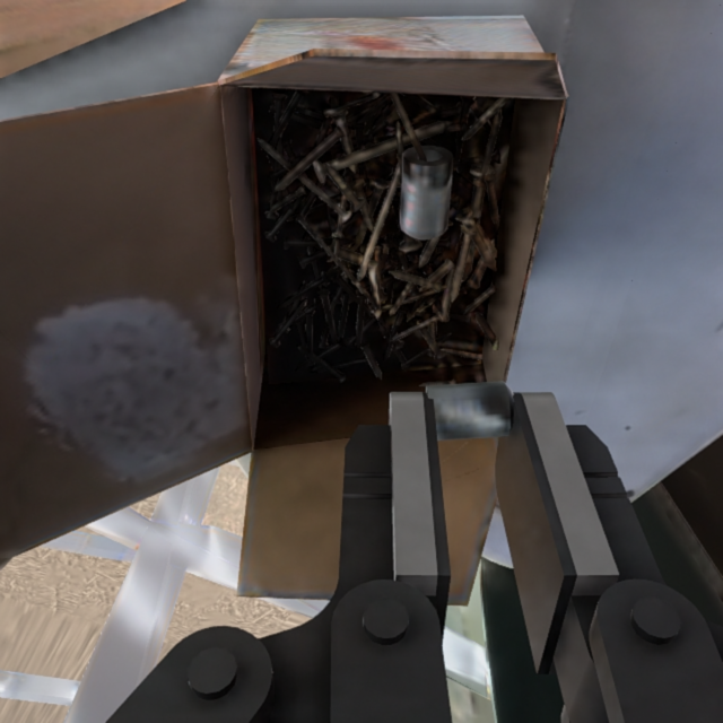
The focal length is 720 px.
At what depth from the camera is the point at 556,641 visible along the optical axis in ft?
0.31

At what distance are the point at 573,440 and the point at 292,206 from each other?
0.08 metres

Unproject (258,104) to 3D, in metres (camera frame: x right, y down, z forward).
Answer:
(-0.021, -0.053, 0.148)

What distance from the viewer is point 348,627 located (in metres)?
0.08

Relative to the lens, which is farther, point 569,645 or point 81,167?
point 81,167

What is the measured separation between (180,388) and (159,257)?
0.03 metres

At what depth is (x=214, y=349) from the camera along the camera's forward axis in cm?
15.1

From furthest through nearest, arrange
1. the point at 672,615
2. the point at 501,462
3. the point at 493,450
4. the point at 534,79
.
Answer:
the point at 493,450 > the point at 501,462 > the point at 534,79 > the point at 672,615

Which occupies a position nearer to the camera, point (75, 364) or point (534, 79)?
point (534, 79)

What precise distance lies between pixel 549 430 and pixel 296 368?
0.304 ft

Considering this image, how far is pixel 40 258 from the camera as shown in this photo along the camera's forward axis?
0.378 ft

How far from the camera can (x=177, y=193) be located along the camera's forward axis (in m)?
0.13

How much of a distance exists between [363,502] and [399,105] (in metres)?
0.08

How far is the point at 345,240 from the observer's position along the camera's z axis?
0.16 metres

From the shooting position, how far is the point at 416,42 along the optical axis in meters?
0.14

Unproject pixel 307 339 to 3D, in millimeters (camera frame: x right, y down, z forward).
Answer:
(-14, -6, 182)

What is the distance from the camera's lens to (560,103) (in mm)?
122

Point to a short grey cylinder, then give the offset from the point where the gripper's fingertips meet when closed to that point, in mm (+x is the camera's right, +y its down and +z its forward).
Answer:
(461, 410), offset (-2, -9, -5)

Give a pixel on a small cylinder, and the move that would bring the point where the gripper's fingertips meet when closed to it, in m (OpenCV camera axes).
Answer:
(429, 194), offset (-0.004, -0.050, 0.028)
